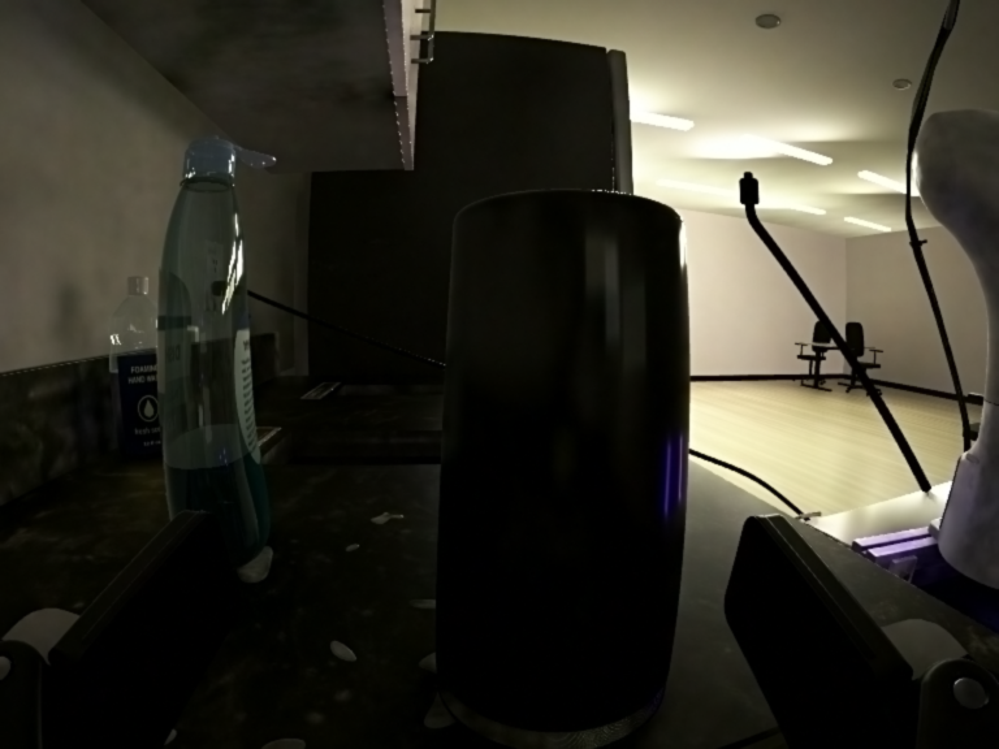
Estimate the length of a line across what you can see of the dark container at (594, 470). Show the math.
True span ≈ 6.9 cm
Edges: (440, 464), (687, 474)
Span in the image = √((687 − 440)² + (474 − 464)²) = 247 px
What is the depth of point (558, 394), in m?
0.114
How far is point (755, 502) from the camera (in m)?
0.330
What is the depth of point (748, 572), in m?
0.067
